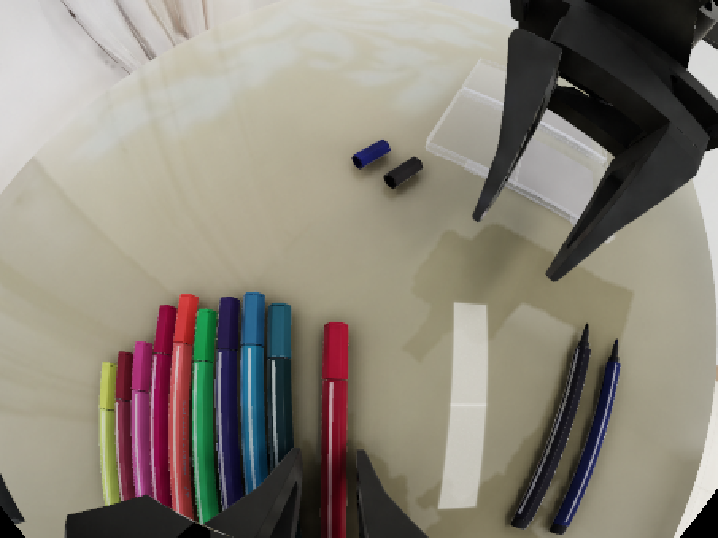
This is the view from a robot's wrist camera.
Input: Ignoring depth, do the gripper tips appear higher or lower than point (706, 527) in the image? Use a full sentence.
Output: The gripper tips are higher in the image.
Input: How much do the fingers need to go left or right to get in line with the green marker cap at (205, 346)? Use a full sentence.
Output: The arm's lateral step to align the jaws with the green marker cap at (205, 346) is 6.0 cm to the left.
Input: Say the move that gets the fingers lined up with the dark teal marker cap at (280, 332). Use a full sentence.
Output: The end effector points straight at the dark teal marker cap at (280, 332) after shifting 2.3 cm to the left and 4.4 cm up.
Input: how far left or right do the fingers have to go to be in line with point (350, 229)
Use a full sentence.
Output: Seen from the wrist camera, point (350, 229) is offset from the fingertips by 0.8 cm to the right.
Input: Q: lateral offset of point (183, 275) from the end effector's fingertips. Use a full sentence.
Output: The left/right gap between the gripper fingers and point (183, 275) measures 8.9 cm to the left.
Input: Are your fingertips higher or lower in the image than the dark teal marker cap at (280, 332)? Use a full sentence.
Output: The fingertips are lower in the image.
